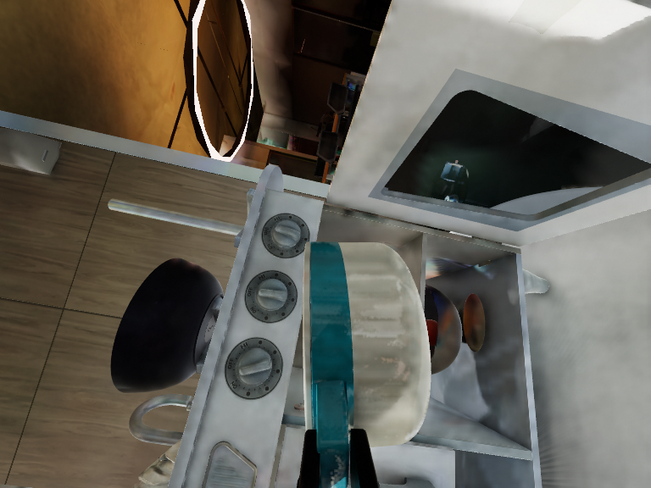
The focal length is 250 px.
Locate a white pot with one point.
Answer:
[376,389]

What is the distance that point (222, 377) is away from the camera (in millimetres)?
250

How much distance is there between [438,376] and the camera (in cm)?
46.8

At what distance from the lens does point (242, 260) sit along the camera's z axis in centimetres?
28.3

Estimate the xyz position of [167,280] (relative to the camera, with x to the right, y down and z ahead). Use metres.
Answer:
(-0.184, 0.042, 0.286)

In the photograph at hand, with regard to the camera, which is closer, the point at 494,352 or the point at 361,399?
the point at 361,399

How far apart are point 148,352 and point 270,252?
0.162 metres

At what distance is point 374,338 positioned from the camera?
10.9cm

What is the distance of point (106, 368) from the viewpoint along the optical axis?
1449mm

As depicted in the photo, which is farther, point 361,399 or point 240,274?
point 240,274

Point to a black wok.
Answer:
(173, 296)

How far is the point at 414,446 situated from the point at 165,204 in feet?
5.963

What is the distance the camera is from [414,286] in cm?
12.6

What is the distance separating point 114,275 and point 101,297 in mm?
146

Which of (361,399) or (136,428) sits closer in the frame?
(361,399)

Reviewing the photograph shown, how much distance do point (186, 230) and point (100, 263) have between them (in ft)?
1.742

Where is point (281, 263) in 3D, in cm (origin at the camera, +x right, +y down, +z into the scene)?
(-5.2, 2.3, 29.4)

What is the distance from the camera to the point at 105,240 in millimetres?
1533

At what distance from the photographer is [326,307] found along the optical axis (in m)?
0.113
